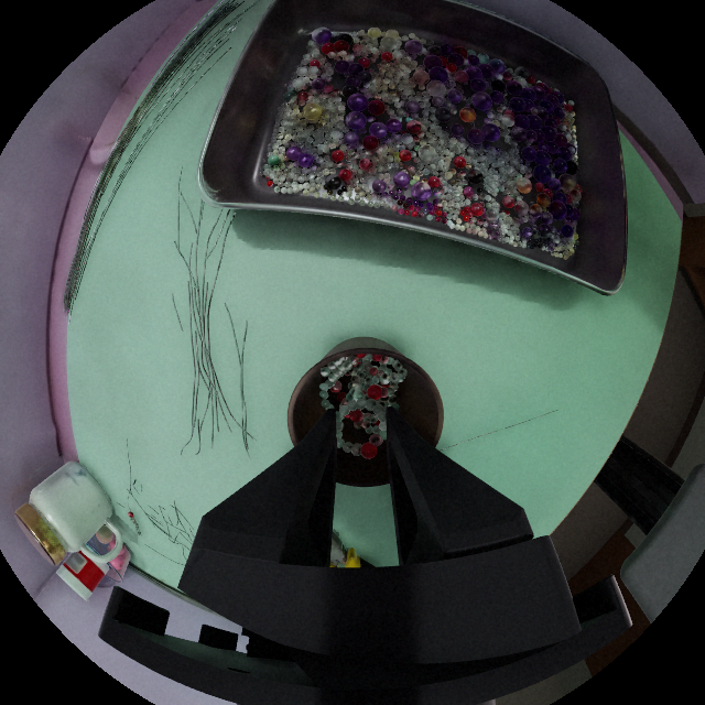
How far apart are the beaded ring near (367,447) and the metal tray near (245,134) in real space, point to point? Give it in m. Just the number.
0.188
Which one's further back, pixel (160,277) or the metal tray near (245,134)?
pixel (160,277)
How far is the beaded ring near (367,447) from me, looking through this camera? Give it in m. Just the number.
0.112
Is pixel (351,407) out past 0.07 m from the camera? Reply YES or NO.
YES
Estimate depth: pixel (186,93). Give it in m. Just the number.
0.124
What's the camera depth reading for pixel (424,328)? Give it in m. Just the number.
0.168
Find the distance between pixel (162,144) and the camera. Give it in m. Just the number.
0.137
